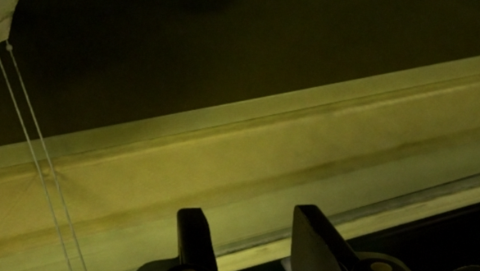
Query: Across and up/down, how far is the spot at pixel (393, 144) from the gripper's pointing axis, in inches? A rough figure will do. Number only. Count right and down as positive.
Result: (+8, +3)
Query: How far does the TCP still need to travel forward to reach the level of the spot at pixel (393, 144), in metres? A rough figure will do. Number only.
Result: 0.36
